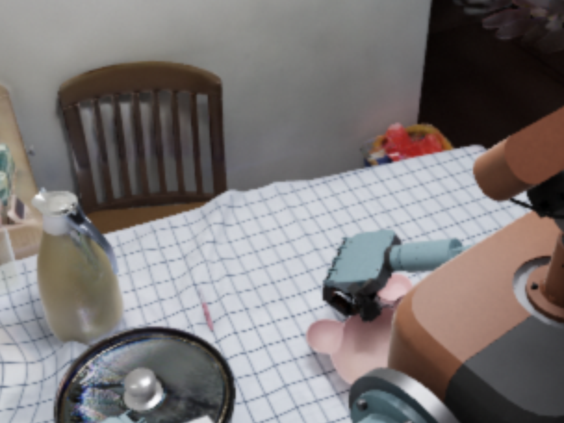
* **measured distance the gold thermos jug at (x=88, y=279) to the wooden chair at (x=179, y=80):** 0.90m.
* **the point at (x=366, y=160) depth value:** 2.52m.
* **the wooden chair at (x=179, y=80) distance from viewpoint:** 2.04m.
* **the gold thermos jug at (x=88, y=279) depth (from camera):** 1.27m.
* **depth of the point at (x=119, y=26):** 1.98m.
